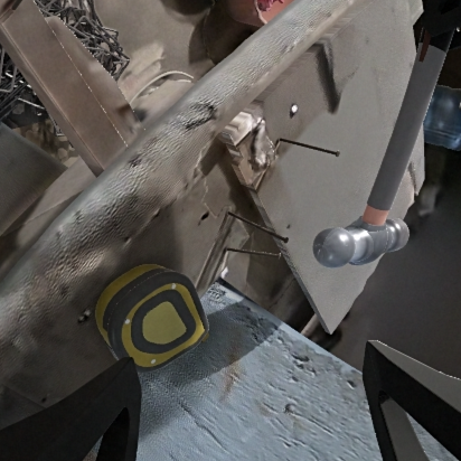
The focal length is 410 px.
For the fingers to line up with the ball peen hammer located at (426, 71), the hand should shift 12.5 cm right.
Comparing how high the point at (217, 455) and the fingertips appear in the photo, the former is lower.
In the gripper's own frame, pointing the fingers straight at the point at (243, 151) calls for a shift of 0.4 cm right and 2.0 cm up.
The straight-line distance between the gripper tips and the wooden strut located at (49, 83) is 24.4 cm.
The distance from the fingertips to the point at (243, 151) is 20.0 cm.
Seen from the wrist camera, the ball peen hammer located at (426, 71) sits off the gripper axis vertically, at 8.2 cm up.
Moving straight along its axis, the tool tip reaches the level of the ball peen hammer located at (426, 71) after 16.7 cm.
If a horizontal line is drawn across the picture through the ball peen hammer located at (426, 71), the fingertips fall below it.
